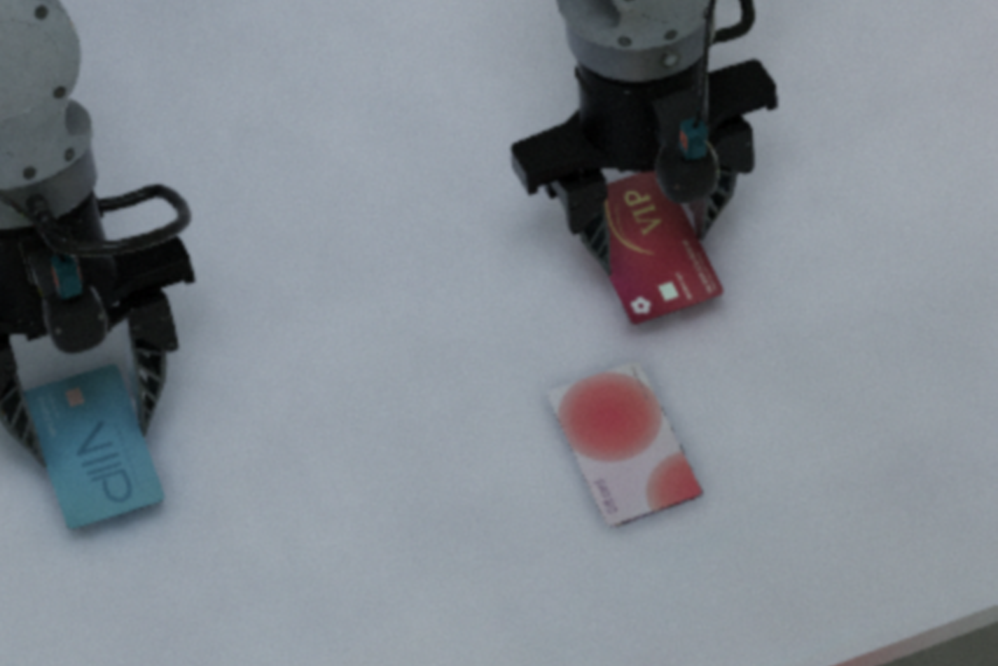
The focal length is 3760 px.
Tell me how far it is between the teal card at <82, 412> and the pink card at <636, 482>.
=> 0.30 m
the pink card at <636, 482>, width
=> 0.05 m
Work out how far the pink card at <636, 482> is from the camera's viewpoint.
=> 1.99 m
